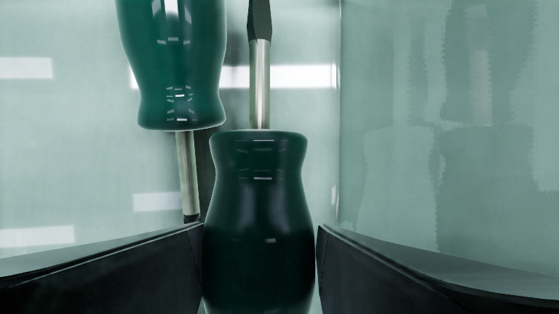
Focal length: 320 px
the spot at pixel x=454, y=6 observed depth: 3 inches
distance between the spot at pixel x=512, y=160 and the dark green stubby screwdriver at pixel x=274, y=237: 2 inches
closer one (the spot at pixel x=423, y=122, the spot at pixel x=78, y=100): The spot at pixel x=423, y=122
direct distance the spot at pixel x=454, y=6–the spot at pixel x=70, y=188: 5 inches
